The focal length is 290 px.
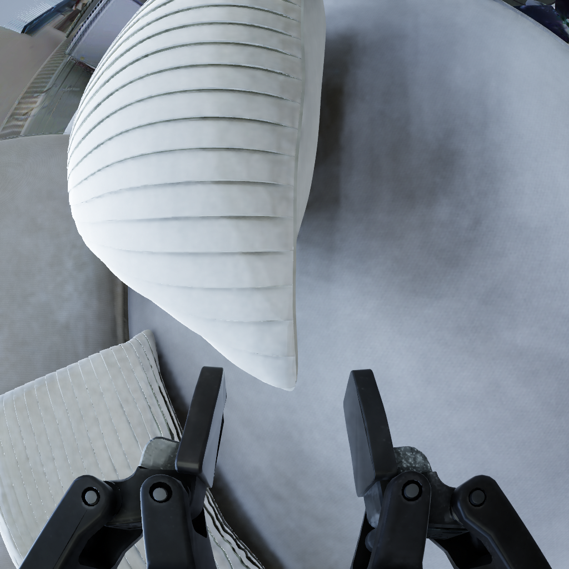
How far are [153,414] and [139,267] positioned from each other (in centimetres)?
17.1

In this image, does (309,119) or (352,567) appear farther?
(309,119)

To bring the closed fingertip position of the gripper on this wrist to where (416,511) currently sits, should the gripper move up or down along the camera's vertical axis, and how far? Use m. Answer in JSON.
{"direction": "down", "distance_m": 0.017}

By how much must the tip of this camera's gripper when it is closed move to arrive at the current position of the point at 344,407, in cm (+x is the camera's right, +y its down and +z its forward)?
(2.1, 1.0, 0.0)

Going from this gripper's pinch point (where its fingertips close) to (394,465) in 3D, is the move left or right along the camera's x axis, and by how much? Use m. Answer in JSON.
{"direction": "right", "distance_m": 0.027}

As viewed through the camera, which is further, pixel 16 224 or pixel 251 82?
pixel 16 224

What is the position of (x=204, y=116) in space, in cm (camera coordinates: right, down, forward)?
(-2.9, -6.1, 9.1)

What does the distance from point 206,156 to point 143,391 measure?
0.729 feet

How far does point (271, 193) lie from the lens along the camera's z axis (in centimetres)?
10.1

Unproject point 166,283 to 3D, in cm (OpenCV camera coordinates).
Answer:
(-4.6, 0.0, 10.7)

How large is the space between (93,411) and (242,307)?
195mm

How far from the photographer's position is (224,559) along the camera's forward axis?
5.99 inches

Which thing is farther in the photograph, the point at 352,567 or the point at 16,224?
the point at 16,224

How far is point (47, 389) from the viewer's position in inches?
7.16

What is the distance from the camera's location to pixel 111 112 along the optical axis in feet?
0.33

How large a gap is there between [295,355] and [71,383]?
0.731 feet

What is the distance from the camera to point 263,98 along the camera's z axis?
3.72 inches

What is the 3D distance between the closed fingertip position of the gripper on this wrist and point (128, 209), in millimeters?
92

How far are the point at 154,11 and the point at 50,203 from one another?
412mm

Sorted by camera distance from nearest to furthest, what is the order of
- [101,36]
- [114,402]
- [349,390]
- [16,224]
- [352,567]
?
[352,567] → [349,390] → [114,402] → [16,224] → [101,36]

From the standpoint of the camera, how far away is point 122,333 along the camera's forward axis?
0.37 m

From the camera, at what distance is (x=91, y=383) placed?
20.7 centimetres

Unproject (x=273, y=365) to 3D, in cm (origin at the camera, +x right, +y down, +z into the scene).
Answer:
(-0.4, 3.0, 10.6)

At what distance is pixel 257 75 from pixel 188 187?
52 millimetres

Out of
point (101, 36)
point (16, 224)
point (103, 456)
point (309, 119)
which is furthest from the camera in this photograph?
point (101, 36)

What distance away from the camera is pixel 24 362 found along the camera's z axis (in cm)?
25.4

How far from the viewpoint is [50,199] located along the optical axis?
0.35m
